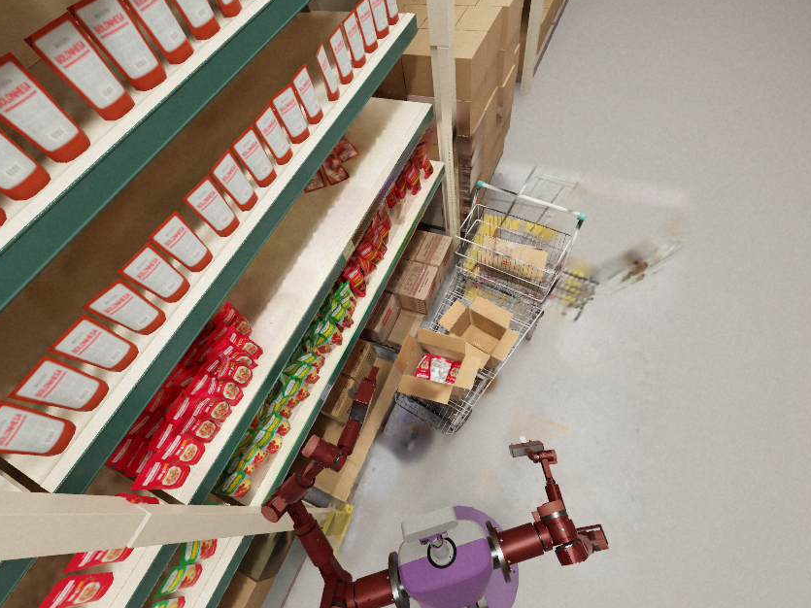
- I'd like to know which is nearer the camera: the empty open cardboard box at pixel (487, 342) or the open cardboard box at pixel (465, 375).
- The open cardboard box
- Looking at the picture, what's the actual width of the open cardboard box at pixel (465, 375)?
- Approximately 0.40 m
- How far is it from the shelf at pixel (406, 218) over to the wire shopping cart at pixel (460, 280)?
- Approximately 0.60 m
